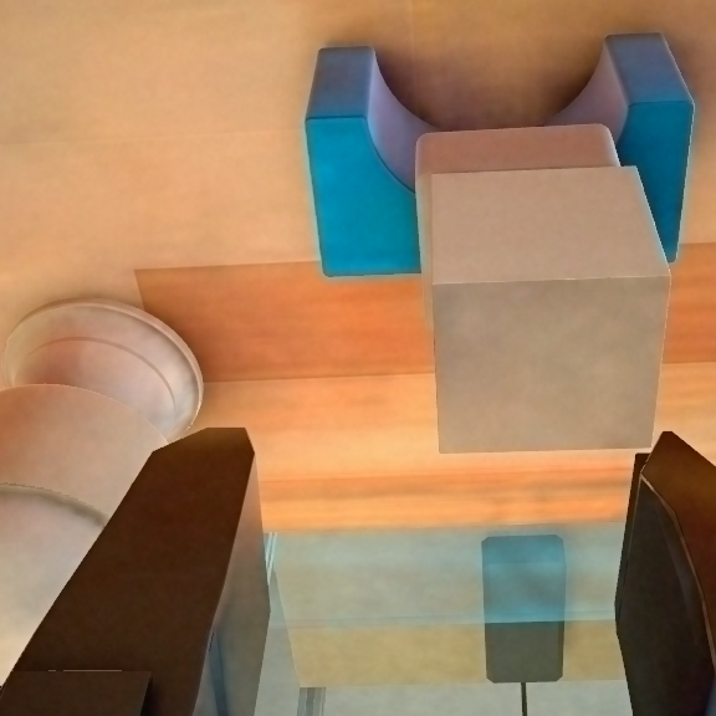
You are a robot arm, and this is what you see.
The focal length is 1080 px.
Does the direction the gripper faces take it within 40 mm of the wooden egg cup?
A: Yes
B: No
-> B
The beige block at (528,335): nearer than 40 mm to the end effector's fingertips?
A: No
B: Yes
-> B
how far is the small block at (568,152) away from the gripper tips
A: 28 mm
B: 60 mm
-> B
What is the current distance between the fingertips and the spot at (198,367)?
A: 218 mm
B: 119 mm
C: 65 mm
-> B
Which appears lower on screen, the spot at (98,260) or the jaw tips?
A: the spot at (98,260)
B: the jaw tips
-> B
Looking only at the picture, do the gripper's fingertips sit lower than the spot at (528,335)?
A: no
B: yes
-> B
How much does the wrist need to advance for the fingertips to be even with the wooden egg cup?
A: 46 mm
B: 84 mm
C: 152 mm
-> B
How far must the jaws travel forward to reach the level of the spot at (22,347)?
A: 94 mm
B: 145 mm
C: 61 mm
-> A
